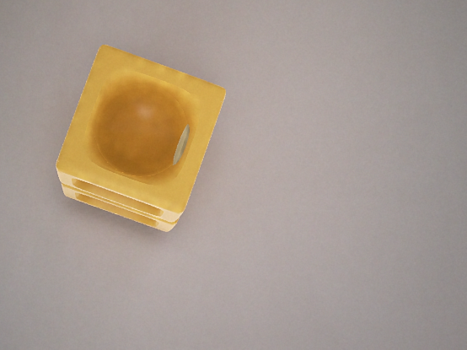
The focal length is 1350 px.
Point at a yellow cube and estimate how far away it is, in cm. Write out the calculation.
Pixel: (118, 137)
Edge pixels: (75, 110), (203, 157)
Span in pixels = sqrt((203 - 75)^2 + (157 - 110)^2) = 136 px
Real span ≈ 4.4 cm
Depth = focal length * real span / span in pixels = 1350 * 4.4 / 136 = 43.7 cm
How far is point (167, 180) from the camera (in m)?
0.44
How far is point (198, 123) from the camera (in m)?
0.44
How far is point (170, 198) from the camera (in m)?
0.43
